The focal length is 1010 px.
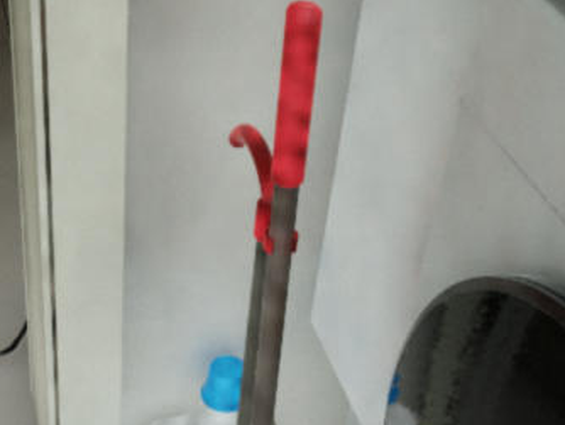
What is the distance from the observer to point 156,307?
3.852 feet

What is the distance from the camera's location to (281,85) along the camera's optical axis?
692 millimetres

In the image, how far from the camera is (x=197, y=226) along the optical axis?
1.127 meters

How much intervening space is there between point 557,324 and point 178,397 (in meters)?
0.731

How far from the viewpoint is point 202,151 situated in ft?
3.528

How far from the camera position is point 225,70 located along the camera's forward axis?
1.031m

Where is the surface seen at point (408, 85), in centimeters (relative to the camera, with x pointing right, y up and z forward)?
(11.6, 11.6, 93.3)

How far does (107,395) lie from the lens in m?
1.212

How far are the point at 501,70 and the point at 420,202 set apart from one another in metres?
0.215

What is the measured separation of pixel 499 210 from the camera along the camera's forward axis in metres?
0.744

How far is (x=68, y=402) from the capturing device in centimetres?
120.1

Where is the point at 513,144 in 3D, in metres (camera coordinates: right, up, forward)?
(0.166, 0.049, 0.720)

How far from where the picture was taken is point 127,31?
0.968 metres

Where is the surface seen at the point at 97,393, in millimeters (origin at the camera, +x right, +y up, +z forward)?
(-218, -215, 1206)
